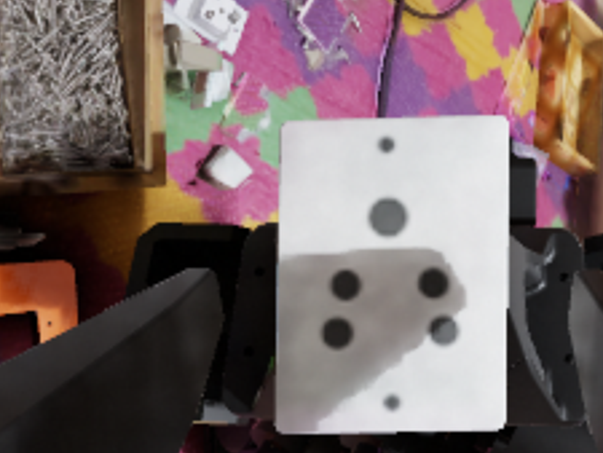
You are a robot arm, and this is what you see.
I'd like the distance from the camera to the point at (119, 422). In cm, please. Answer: ~7.7 centimeters.
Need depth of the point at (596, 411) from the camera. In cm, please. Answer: ~7.8 centimeters.
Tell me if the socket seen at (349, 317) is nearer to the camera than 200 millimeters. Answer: Yep.
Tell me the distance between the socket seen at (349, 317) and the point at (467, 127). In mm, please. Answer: ~41 millimeters.
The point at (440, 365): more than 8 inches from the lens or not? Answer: Nope.
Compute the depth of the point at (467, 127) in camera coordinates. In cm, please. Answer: ~10.8 centimeters.
